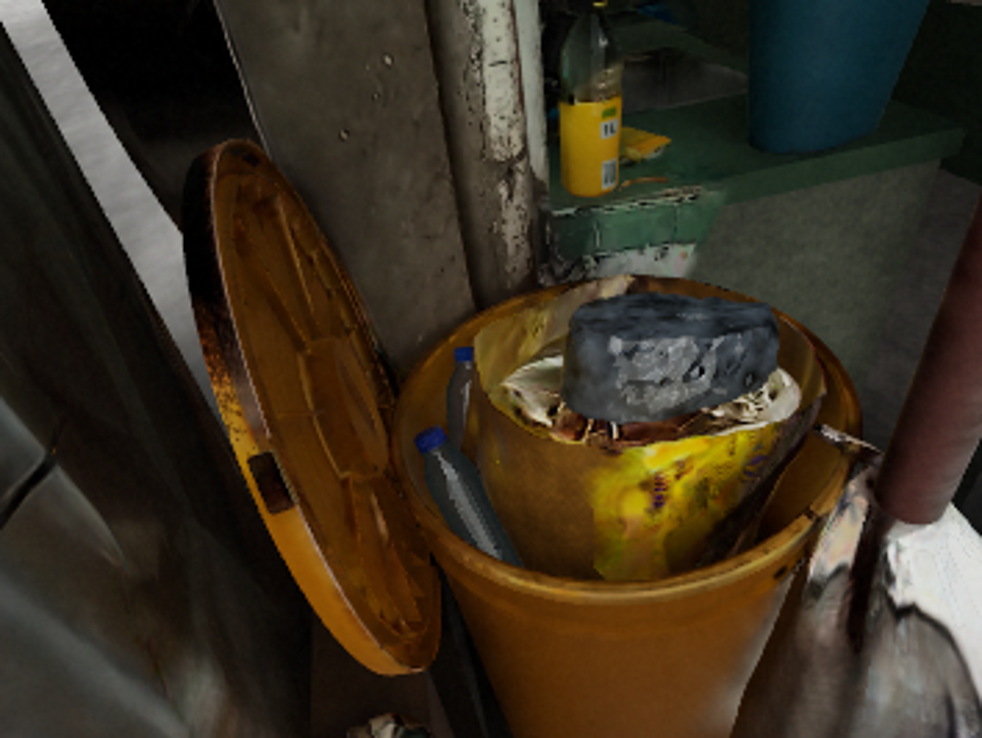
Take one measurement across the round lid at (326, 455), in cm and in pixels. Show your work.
Real size ≈ 39.6 cm
Endpoints: (211, 147), (408, 673)
Apparent size = sqrt((408 - 211)^2 + (673 - 147)^2) = 562 px
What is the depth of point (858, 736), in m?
0.478
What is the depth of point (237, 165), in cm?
48.7
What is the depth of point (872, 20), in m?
0.842
